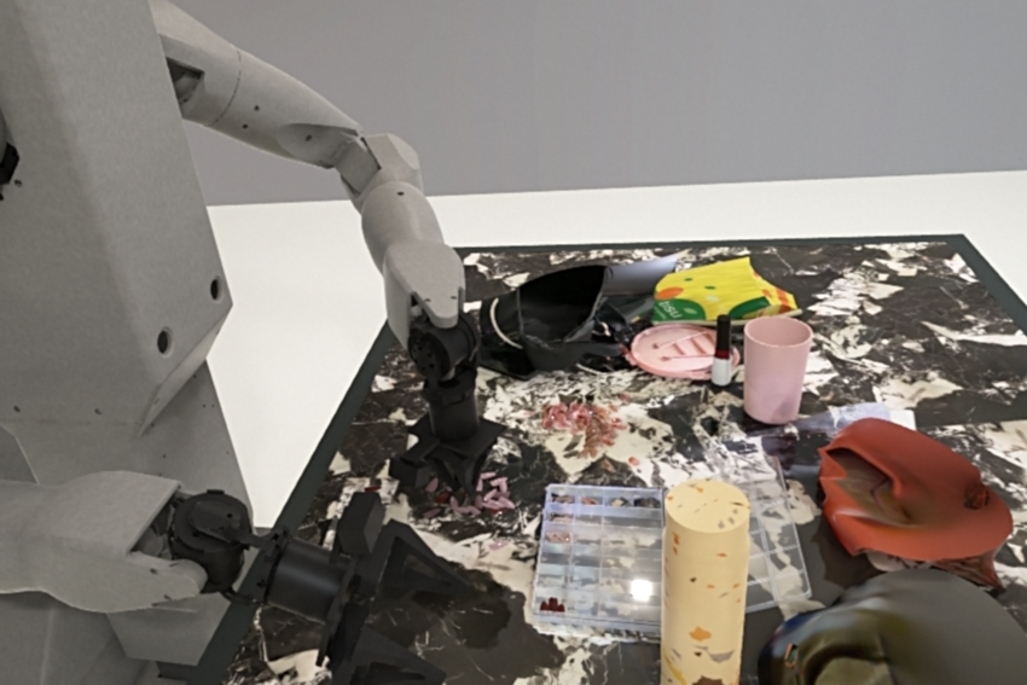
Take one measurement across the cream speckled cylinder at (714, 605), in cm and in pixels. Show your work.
Real size ≈ 6.4 cm
Opposite edges: (662, 605), (745, 606)
Apparent size = √((745 − 662)² + (606 − 605)²) = 83 px
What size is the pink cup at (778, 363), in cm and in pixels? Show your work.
Real size ≈ 14.1 cm
Opposite edges: (778, 316), (778, 422)
Apparent size = 422 − 316 = 106 px
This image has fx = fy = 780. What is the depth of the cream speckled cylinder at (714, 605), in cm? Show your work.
Distance = focal length × real size ÷ apparent size = 780 × 6.4 ÷ 83 = 60.1 cm
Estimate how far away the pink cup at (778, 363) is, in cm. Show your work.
Distance = focal length × real size ÷ apparent size = 780 × 14.1 ÷ 106 = 103.8 cm
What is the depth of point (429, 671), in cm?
60.1
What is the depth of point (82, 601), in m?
0.68
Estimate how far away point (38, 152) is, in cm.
69.0
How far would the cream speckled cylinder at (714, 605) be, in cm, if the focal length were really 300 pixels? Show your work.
Distance = focal length × real size ÷ apparent size = 300 × 6.4 ÷ 83 = 23.1 cm
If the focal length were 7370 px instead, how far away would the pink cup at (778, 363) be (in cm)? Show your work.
Distance = focal length × real size ÷ apparent size = 7370 × 14.1 ÷ 106 = 980.3 cm
